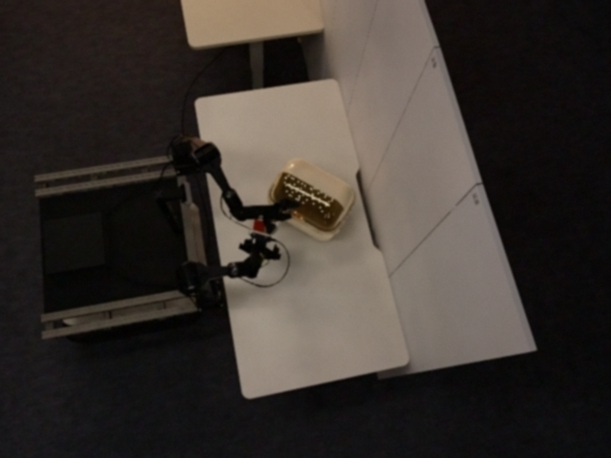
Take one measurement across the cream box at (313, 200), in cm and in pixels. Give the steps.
True size ≈ 34.3 cm
Edges: (274, 178), (346, 219)
Apparent size = √((346 - 274)² + (219 - 178)²) = 83 px
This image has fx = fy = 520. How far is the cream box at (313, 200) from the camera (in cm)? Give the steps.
Depth = focal length · true size / apparent size = 520 · 34.3 / 83 = 214.9 cm
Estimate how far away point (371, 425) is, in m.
2.795
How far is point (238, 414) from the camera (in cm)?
277.1
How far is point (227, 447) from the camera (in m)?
2.717
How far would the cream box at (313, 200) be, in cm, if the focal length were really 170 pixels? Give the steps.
Depth = focal length · true size / apparent size = 170 · 34.3 / 83 = 70.3 cm
